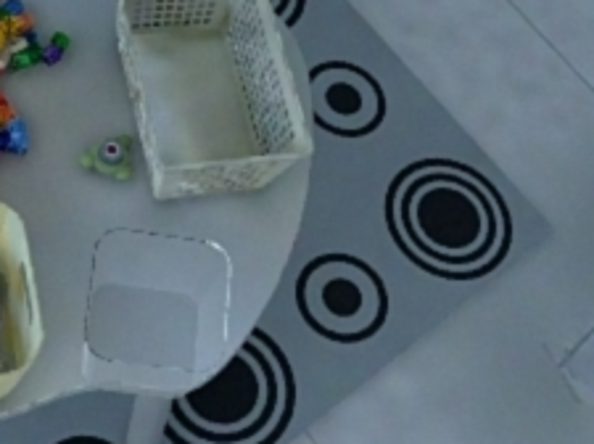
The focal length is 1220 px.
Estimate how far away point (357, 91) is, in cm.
193.4
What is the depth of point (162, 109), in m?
1.267
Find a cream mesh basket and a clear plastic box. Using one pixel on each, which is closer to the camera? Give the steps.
Cream mesh basket: at (199, 91), depth: about 128.8 cm
Clear plastic box: at (146, 284), depth: about 116.3 cm
Depths: 116.3 < 128.8
Answer: clear plastic box
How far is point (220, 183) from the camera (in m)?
1.211
